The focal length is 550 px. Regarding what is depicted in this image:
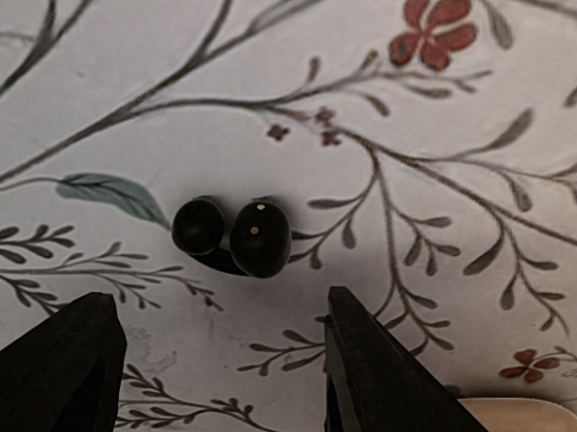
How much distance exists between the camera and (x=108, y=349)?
10.5 cm

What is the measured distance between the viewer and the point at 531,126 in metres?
0.11

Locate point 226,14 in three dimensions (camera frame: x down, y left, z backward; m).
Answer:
(-0.037, 0.012, -0.102)

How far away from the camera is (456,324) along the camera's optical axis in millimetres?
150

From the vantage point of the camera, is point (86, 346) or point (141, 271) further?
point (141, 271)

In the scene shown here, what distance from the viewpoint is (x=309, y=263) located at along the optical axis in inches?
5.44

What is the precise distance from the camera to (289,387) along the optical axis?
0.17 metres

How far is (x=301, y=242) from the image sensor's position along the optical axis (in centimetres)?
13.4

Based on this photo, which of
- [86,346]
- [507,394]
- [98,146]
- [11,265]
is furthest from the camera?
[507,394]

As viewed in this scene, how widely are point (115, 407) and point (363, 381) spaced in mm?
57

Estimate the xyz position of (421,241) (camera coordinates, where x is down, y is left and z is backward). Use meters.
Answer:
(0.006, -0.032, -0.133)

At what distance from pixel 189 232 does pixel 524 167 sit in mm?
73

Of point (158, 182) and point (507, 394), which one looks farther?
point (507, 394)

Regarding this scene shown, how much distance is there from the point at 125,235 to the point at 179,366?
0.164 feet

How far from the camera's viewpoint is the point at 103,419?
10.2cm

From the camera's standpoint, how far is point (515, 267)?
138 mm

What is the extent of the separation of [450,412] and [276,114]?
6.8cm
